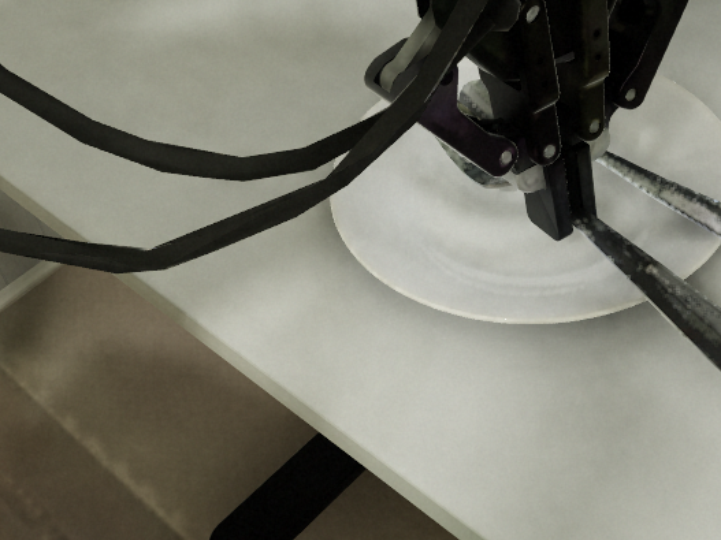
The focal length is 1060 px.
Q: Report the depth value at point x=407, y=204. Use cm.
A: 46.4
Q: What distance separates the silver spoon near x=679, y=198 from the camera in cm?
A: 42.2
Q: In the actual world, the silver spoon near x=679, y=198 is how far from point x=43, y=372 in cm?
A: 116.1
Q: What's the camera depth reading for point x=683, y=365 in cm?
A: 39.1
